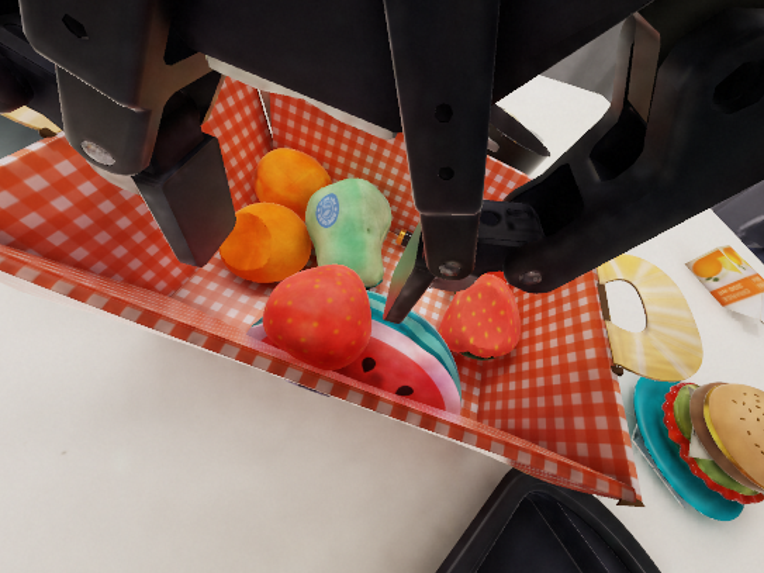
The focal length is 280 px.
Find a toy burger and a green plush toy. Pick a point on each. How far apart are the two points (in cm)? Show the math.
Toy burger: at (711, 424), depth ~ 20.2 cm
Green plush toy: at (351, 220), depth ~ 18.5 cm
Offset in the image plane ~ 29.1 cm
Depth offset = 20.2 - 18.5 = 1.7 cm
Straight-line distance = sqrt(offset in the image plane**2 + depth offset**2) = sqrt(29.1**2 + 1.7**2) = 29.1 cm
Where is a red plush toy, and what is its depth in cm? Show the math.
Position in the image: (315, 331)
Opposite edges: (263, 317), (371, 317)
Apparent size = 371 - 263 = 108 px
True size ~ 4.5 cm
Distance from the camera = focal length * true size / apparent size = 280 * 4.5 / 108 = 11.7 cm
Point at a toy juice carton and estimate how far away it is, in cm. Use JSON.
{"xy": [743, 289], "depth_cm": 35.3}
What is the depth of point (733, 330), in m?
0.351
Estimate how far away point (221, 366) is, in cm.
16.9
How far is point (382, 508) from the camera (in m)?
0.155
